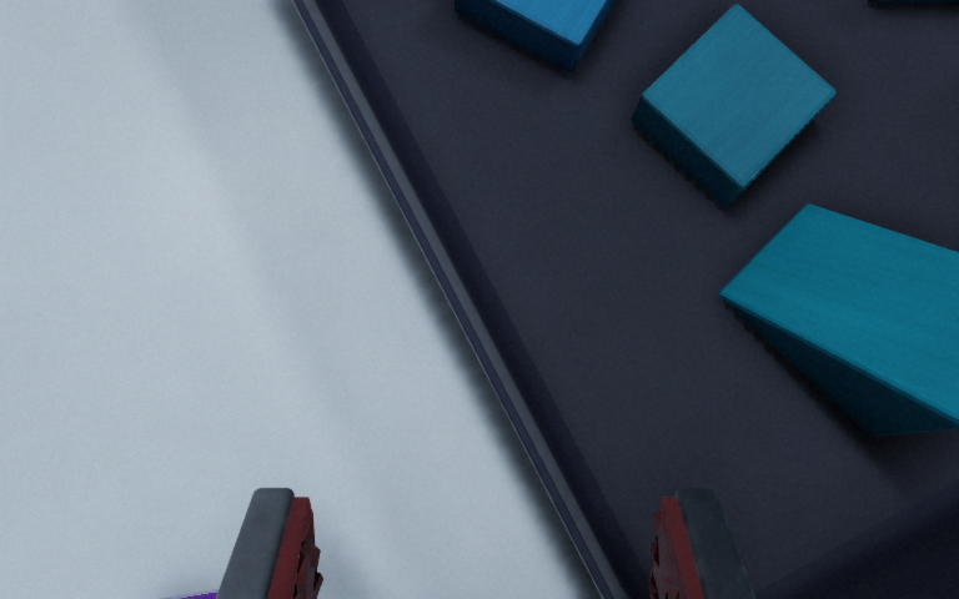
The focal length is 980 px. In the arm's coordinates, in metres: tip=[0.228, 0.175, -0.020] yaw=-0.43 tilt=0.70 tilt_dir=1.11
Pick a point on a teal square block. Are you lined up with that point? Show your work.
Teal square block: at (716, 85)
Going straight down, the gripper lands at: (475, 529)
Error right in the image ≈ 0.047 m
Error up in the image ≈ 0.087 m
Image right, in the arm's axes = (cos(yaw), sin(yaw)) = (cos(-0.43), sin(-0.43)) = (0.909, -0.417)
Image up, in the arm's axes = (-sin(yaw), cos(yaw)) = (0.417, 0.909)
Move = error right × image right + error up × image up = 0.047 × (0.909, -0.417) + 0.087 × (0.417, 0.909) = (0.079, 0.059) m
Target = tip + move = (0.228, 0.175) + (0.079, 0.059) = (0.307, 0.234) m
Distance to move = √(0.079² + 0.059²) = 0.099 m
Lined up (within 0.02 m)? 0.099 ≥ 0.02, so no
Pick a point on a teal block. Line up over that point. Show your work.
Teal block: at (814, 288)
Going straight down, the gripper lands at: (475, 529)
Error right in the image ≈ 0.065 m
Error up in the image ≈ 0.046 m
Image right, in the arm's axes = (cos(yaw), sin(yaw)) = (cos(-0.43), sin(-0.43)) = (0.909, -0.417)
Image up, in the arm's axes = (-sin(yaw), cos(yaw)) = (0.417, 0.909)
Move = error right × image right + error up × image up = 0.065 × (0.909, -0.417) + 0.046 × (0.417, 0.909) = (0.078, 0.015) m
Target = tip + move = (0.228, 0.175) + (0.078, 0.015) = (0.306, 0.190) m
Distance to move = √(0.078² + 0.015²) = 0.079 m
Lined up already (within 0.02 m)? 0.079 ≥ 0.02, so no
